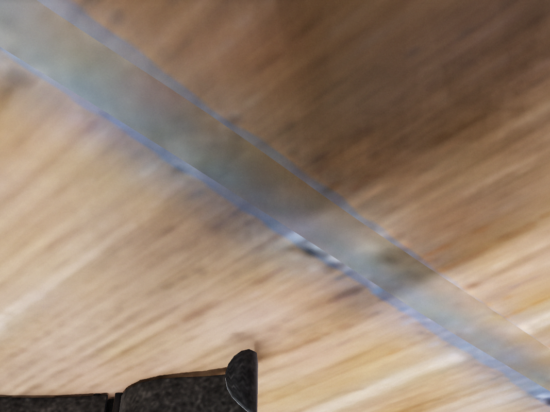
<question>Give me the range from the camera to the surface at (345, 286). Measure in cm.</question>
<answer>19.7</answer>
<question>Give me the range from the camera to the surface at (246, 261). Measure in cm.</question>
<answer>18.8</answer>
<question>Give me the range from the camera to the surface at (439, 352). Measure in cm.</question>
<answer>22.4</answer>
<question>Give me the range from the camera to the surface at (380, 390). Measure in cm.</question>
<answer>24.3</answer>
<question>Give me the range from the camera to the surface at (210, 209). Measure in cm.</question>
<answer>17.2</answer>
